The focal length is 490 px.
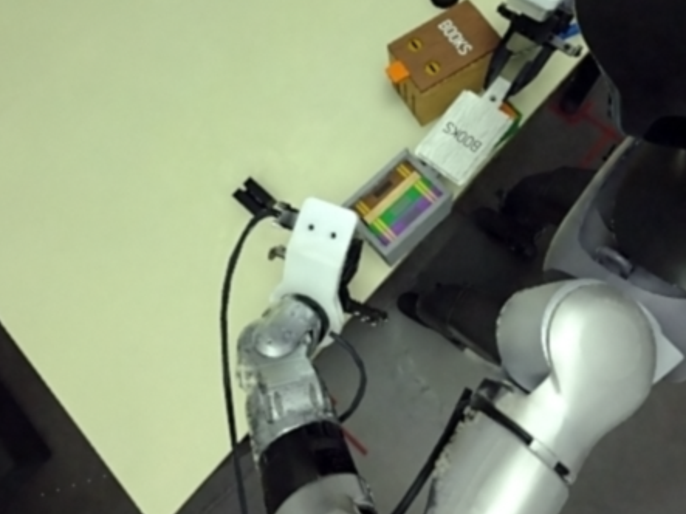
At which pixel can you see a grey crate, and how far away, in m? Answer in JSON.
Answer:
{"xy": [432, 214], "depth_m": 0.523}

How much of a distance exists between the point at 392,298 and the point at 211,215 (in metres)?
0.80

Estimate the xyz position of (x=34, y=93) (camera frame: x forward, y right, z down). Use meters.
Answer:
(0.726, -0.454, -0.245)

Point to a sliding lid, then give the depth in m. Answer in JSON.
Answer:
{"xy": [448, 140], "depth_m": 0.524}

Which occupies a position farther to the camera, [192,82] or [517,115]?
[192,82]

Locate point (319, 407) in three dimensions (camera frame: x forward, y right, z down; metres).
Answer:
(0.358, -0.014, 0.102)

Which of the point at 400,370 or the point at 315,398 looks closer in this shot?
the point at 315,398

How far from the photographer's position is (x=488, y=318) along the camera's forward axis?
699 millimetres

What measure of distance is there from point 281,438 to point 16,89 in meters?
0.71

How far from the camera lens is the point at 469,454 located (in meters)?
0.27

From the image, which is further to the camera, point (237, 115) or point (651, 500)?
point (651, 500)

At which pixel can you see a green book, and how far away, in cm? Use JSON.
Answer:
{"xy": [380, 226], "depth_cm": 53.4}

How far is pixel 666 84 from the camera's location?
0.16 m

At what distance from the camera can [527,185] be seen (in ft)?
2.79

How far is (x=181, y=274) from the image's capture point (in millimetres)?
637

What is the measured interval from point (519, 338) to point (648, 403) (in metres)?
1.16

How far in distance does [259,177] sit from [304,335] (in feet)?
1.00

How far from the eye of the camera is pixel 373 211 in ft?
1.77

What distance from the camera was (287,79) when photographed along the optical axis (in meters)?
0.66

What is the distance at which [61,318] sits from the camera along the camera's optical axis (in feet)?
2.14
